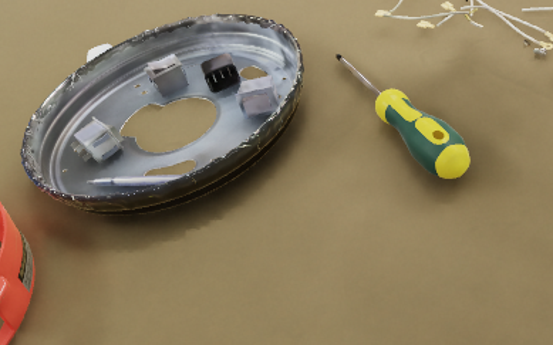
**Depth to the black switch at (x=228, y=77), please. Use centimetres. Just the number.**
65.3

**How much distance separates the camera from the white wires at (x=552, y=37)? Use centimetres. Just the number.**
55.5

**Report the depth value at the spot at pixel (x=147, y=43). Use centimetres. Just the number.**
70.5

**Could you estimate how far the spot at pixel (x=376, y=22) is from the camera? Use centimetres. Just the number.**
65.6

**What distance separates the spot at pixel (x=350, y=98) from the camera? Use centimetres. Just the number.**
58.1

